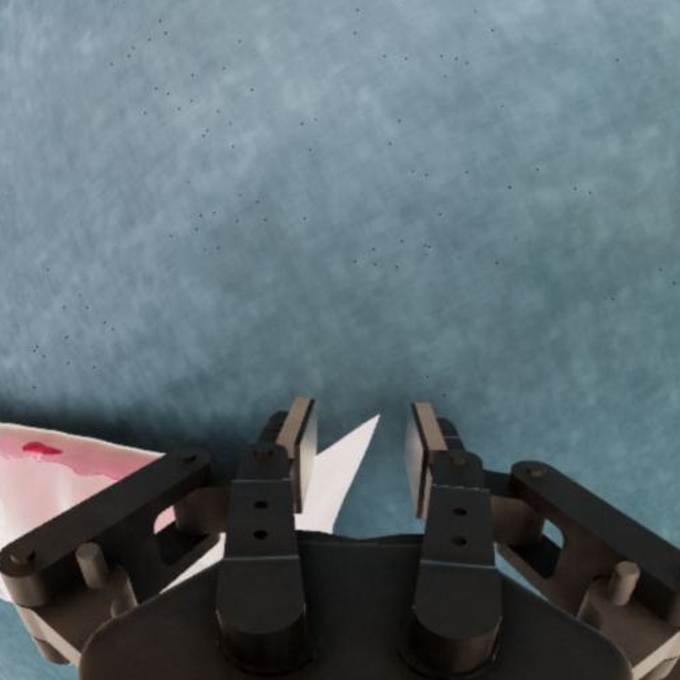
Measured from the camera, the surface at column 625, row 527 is 77mm away.
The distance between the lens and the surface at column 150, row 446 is 206mm.
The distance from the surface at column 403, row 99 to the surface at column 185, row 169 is 88mm.
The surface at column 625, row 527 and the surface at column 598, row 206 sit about 109mm from each other.
